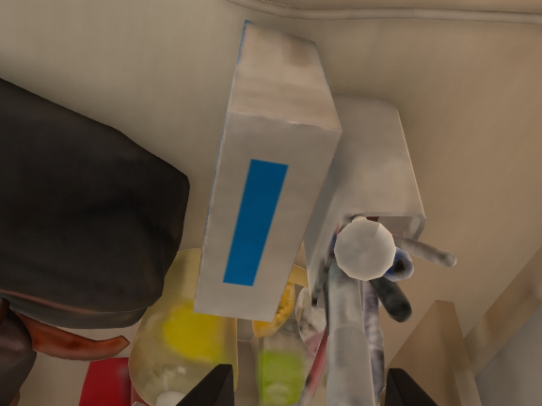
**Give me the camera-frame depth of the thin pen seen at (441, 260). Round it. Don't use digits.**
Twenty-four centimetres.

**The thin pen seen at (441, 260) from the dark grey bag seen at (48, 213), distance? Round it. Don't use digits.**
Twenty centimetres.

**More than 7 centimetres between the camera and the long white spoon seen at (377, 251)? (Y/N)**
Y.

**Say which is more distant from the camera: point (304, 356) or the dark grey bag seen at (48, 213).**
Point (304, 356).

